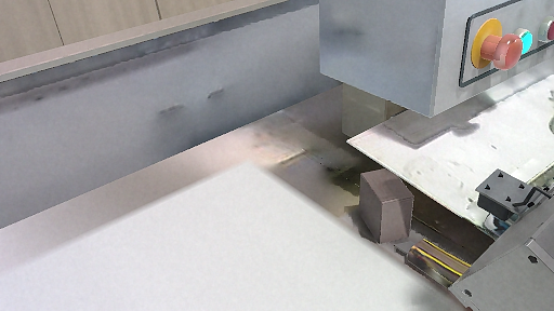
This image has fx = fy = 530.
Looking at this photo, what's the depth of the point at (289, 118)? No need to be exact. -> About 75 centimetres
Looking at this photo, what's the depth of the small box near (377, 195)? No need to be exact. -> About 51 centimetres
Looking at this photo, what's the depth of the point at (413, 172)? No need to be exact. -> About 53 centimetres
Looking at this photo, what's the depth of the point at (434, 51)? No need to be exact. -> About 50 centimetres
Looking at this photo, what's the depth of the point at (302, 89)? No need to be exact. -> About 131 centimetres
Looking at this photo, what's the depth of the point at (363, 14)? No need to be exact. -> About 56 centimetres
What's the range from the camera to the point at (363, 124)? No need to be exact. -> About 67 centimetres
